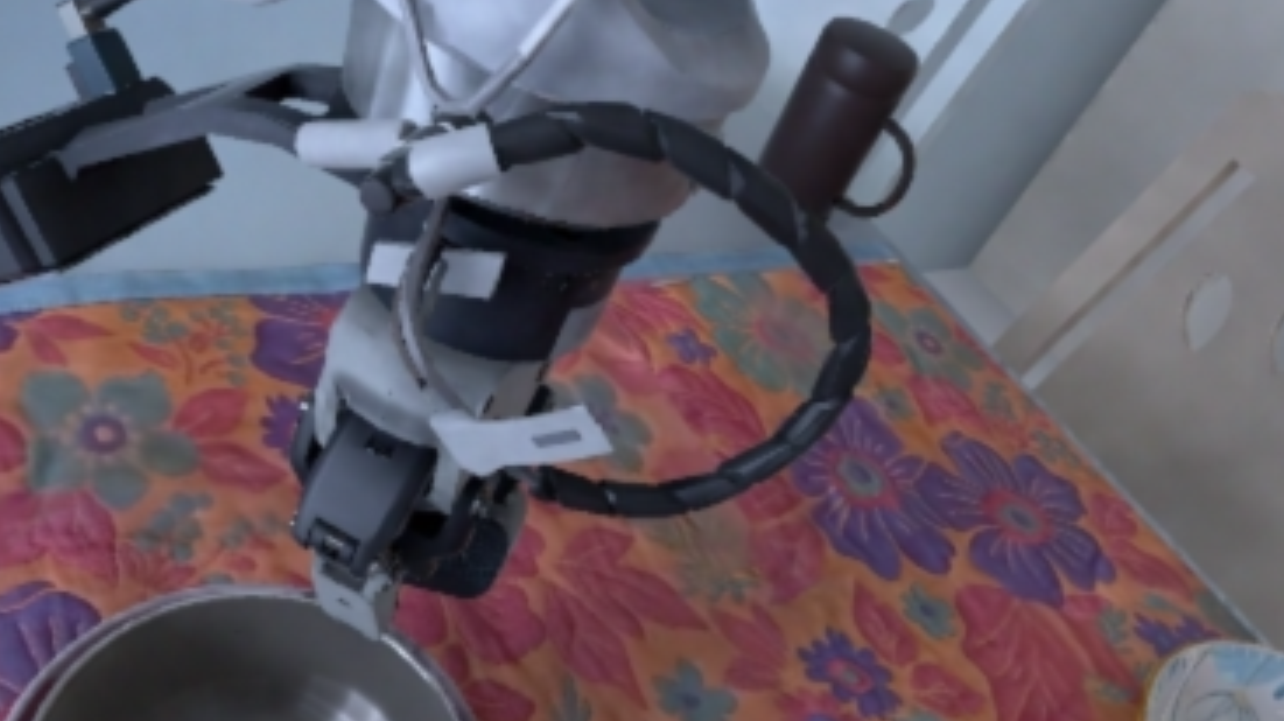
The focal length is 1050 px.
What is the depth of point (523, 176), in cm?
18.3
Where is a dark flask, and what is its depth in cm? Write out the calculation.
Position in the image: (799, 141)
Endpoints: (773, 124), (905, 193)
Size in pixels = √((905 − 773)² + (193 − 124)²) = 149 px
Actual size ≈ 9.9 cm
Depth = focal length × actual size ÷ size in pixels = 1050 × 9.9 ÷ 149 = 69.8 cm
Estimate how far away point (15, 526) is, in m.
0.402
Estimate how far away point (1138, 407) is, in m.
0.826
